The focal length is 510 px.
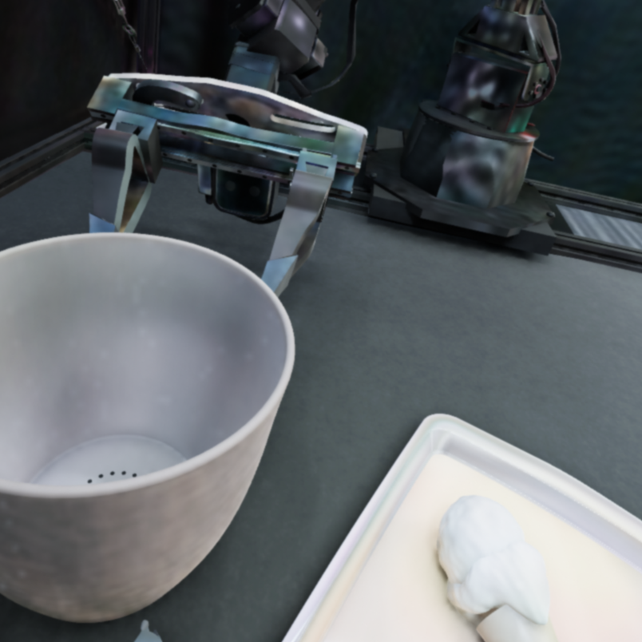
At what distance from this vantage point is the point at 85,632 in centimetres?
20.3

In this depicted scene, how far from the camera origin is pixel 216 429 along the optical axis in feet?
0.805

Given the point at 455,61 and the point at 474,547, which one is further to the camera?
the point at 455,61

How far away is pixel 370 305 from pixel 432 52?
0.499 meters

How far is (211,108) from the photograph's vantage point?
0.888ft

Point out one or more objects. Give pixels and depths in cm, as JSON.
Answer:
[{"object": "grey round container", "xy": [55, 361], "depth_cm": 22.9}]

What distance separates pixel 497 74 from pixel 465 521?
0.421 metres

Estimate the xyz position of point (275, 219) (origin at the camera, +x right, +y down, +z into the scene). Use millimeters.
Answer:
(-38, -84, 407)

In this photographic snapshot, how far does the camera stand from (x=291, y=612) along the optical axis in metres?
0.225

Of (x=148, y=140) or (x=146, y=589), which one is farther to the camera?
(x=148, y=140)

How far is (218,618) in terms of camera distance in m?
0.217

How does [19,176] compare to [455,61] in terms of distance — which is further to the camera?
[455,61]

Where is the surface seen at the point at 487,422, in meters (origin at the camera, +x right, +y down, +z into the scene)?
(0.102, 0.059, 0.335)

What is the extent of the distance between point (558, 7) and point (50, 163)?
0.667m

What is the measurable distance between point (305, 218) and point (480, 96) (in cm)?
35.3

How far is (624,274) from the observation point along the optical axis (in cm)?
55.1

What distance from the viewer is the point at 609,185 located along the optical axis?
75.4 centimetres

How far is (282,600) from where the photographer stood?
0.748 ft
